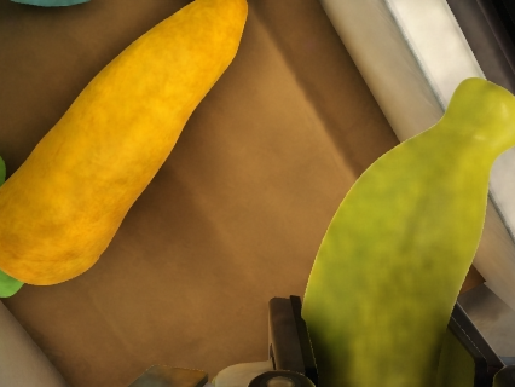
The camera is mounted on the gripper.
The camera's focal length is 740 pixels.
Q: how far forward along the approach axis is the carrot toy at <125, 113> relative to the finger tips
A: About 5.2 centimeters.
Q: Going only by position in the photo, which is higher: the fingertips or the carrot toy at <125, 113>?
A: The carrot toy at <125, 113>.
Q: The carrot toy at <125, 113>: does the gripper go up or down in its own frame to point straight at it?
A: Up.
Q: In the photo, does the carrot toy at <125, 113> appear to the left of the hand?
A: yes
